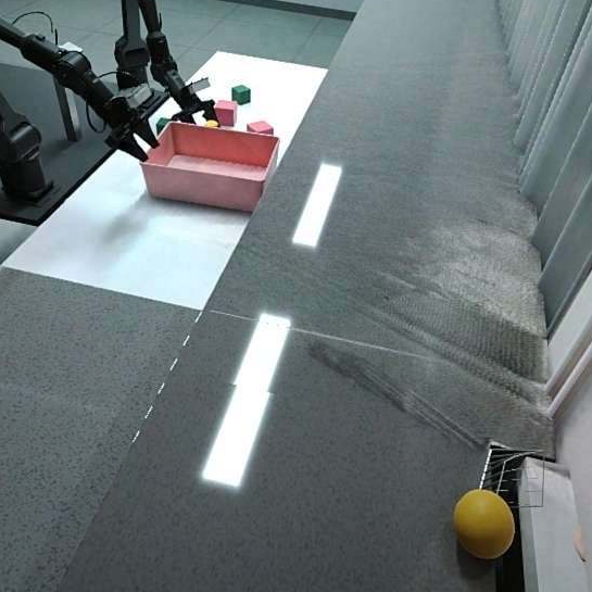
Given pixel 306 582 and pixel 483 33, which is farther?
pixel 483 33

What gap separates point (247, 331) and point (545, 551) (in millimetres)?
553

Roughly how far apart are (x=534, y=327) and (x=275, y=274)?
507 mm

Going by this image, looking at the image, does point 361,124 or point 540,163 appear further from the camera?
point 361,124

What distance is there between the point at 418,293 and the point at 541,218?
0.35 metres

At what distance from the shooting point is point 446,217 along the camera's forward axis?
124.9 centimetres

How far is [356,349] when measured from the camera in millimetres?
940

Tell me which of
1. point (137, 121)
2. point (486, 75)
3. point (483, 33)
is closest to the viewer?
point (137, 121)

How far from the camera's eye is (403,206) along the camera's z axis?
4.161 feet

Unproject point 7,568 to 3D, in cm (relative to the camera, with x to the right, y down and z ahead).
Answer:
(-34.2, 32.2, 65.9)

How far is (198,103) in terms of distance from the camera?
1544 mm

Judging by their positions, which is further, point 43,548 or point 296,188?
point 296,188

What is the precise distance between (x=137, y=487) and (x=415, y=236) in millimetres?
764

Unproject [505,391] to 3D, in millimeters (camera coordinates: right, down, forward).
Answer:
(351, 159, 895)

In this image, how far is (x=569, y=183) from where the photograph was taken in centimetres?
105.9

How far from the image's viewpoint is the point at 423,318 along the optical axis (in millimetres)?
1004

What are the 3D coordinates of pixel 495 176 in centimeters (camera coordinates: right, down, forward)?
(53.0, -31.7, 140.3)

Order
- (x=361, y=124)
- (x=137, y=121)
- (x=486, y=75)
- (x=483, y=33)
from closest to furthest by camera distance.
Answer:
(x=137, y=121)
(x=361, y=124)
(x=486, y=75)
(x=483, y=33)

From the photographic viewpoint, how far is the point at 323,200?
1.26m

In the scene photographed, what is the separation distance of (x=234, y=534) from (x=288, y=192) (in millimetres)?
798

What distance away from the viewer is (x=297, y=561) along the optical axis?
684 mm

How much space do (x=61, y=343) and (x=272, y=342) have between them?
1.141ft

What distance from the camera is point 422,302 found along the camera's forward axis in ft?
3.40
